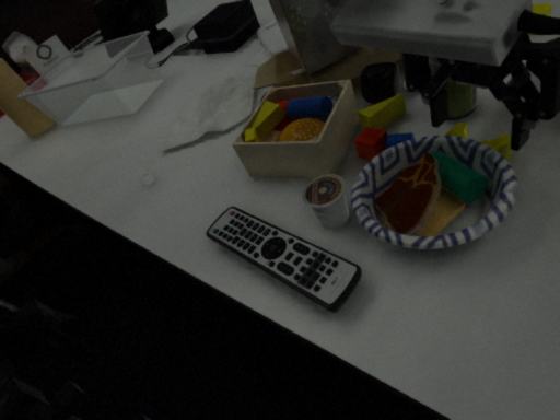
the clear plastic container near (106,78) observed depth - 79.6cm
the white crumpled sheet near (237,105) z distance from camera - 69.9cm
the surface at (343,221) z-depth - 41.6cm
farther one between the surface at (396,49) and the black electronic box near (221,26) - the black electronic box near (221,26)
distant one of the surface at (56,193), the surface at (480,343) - the surface at (56,193)
